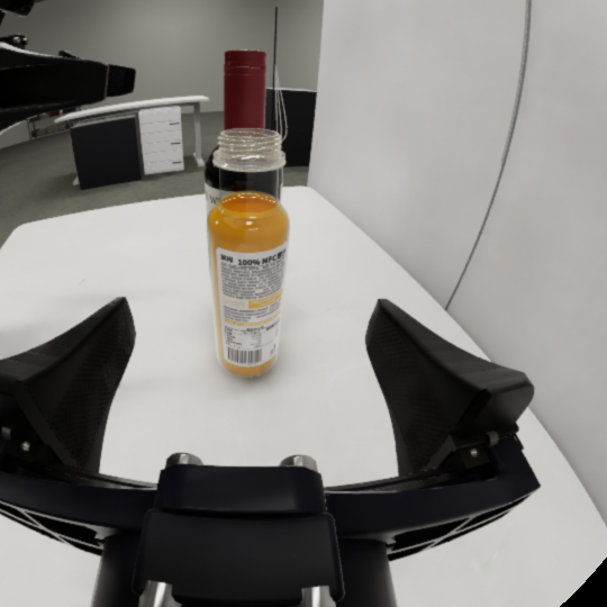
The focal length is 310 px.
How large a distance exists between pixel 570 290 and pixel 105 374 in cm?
32.3

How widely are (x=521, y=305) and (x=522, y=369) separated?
65mm

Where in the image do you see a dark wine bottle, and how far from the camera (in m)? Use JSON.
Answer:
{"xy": [236, 87], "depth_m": 0.166}

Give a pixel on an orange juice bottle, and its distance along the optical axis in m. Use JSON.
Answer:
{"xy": [248, 208], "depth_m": 0.162}

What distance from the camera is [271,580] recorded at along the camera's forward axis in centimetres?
2.2

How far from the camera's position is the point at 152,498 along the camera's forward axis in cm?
3.6

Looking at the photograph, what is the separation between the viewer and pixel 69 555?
111 millimetres

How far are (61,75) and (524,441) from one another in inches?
16.82

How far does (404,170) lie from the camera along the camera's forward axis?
36.2 cm

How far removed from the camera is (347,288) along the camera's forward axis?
0.361 meters

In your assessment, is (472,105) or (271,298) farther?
(472,105)

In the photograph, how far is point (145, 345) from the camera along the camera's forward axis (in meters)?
0.258

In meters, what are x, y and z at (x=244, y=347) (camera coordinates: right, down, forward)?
(-0.043, 0.033, 0.224)

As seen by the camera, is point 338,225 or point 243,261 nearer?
point 243,261

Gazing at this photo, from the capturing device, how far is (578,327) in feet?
0.654

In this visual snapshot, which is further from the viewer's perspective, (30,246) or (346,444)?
(30,246)

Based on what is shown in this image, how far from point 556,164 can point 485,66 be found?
0.384 ft

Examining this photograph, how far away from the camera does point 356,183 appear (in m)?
0.463

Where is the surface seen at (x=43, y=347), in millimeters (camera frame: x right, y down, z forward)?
(-74, 15, 66)
